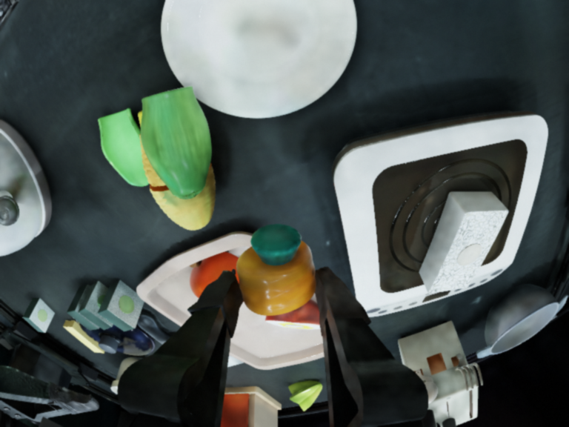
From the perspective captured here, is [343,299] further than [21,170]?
No

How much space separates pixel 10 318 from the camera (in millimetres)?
309

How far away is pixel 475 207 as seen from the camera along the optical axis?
0.132 m

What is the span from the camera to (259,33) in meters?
0.124

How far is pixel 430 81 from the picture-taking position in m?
0.141

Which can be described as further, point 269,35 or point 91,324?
point 91,324

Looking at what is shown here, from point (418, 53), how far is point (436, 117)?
4.3 centimetres

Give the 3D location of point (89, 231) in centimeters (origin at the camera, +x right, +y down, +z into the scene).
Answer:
(-17.2, 1.6, 20.6)

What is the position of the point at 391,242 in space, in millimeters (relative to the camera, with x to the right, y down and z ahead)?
(68, 19, 170)

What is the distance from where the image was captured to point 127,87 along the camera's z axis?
0.139 m

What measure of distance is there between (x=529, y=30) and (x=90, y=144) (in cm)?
31.4

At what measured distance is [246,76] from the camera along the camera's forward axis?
138 mm

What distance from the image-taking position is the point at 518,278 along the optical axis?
0.269 m

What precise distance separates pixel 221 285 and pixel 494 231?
0.159 metres

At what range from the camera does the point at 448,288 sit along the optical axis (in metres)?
0.170

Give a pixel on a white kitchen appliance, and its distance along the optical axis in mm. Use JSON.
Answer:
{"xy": [410, 168], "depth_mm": 138}

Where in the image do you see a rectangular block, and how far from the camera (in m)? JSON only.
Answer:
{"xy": [473, 234], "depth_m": 0.140}

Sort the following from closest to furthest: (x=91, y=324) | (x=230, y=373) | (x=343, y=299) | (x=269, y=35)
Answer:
(x=343, y=299) → (x=269, y=35) → (x=91, y=324) → (x=230, y=373)

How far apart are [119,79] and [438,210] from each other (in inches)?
8.27

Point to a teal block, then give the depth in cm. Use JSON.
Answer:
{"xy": [128, 307], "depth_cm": 23.7}
